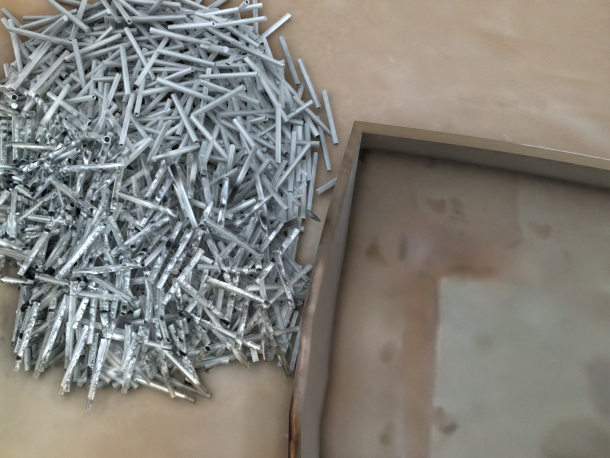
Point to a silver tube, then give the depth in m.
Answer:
(58, 277), 0.316 m

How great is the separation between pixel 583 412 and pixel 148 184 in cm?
24.4

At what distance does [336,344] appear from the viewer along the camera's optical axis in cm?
32.3

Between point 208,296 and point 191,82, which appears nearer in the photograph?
point 208,296

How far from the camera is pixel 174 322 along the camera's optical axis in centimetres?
32.8

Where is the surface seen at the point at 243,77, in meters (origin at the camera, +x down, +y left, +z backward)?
(-0.089, 0.036, -0.371)

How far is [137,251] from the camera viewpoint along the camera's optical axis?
33.4 cm

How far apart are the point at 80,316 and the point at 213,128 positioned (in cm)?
12.9

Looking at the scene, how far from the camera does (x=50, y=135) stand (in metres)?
0.358

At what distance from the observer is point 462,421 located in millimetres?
298

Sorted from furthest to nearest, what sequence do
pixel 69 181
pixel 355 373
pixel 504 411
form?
pixel 69 181 > pixel 355 373 > pixel 504 411

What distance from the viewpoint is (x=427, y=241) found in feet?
1.083

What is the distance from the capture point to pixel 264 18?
36.4cm

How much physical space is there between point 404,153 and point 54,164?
0.194 metres

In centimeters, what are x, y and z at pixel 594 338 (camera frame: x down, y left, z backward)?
(5.1, -13.7, -29.7)

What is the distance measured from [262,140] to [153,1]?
0.113 m

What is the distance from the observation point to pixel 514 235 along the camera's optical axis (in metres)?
0.321

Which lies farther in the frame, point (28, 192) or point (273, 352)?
point (28, 192)
